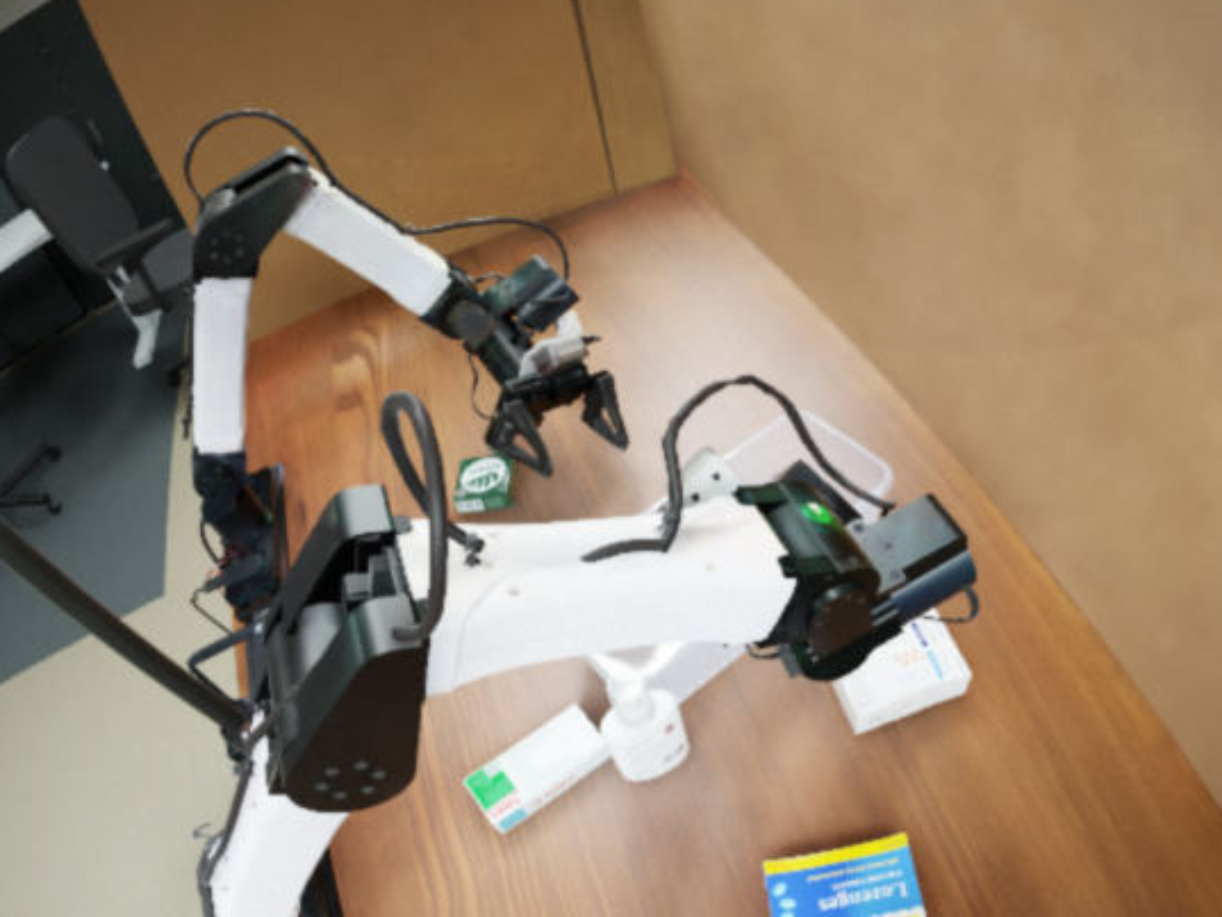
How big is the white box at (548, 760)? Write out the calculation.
Real size ≈ 11.8 cm
Endpoints: (482, 807), (595, 729)
Size in the image = √((595 - 482)² + (807 - 729)²) = 137 px
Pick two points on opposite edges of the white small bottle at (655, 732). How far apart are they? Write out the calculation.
Real size ≈ 6.1 cm
Endpoints: (612, 754), (682, 719)
Size in the image = √((682 - 612)² + (754 - 719)²) = 78 px
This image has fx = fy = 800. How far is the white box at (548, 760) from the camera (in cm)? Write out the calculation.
Depth = focal length · real size / size in the image = 800 · 11.8 / 137 = 68.9 cm
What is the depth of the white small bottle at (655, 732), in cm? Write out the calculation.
Depth = focal length · real size / size in the image = 800 · 6.1 / 78 = 62.6 cm
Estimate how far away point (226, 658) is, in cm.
174.2
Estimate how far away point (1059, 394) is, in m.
0.598
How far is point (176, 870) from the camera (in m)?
1.424
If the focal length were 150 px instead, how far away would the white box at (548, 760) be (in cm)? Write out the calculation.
Depth = focal length · real size / size in the image = 150 · 11.8 / 137 = 12.9 cm
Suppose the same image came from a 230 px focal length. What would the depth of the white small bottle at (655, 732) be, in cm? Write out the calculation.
Depth = focal length · real size / size in the image = 230 · 6.1 / 78 = 18.0 cm
